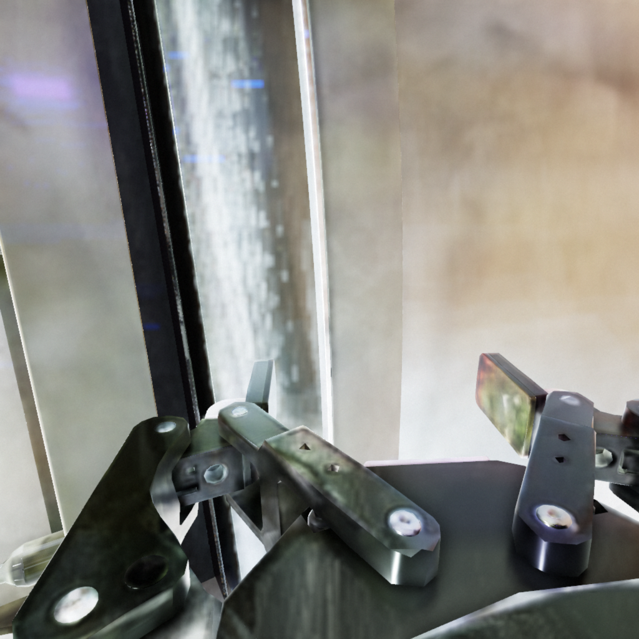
Camera distance of pixel (359, 292)? Say it as you would aloud. -> one hundred sixty-one millimetres
For this image, determine the depth of pixel (634, 510). Say it as you would aloud. -> four hundred thirteen millimetres
Camera distance of pixel (490, 526)? Say it as you would aloud. -> seventy-six millimetres
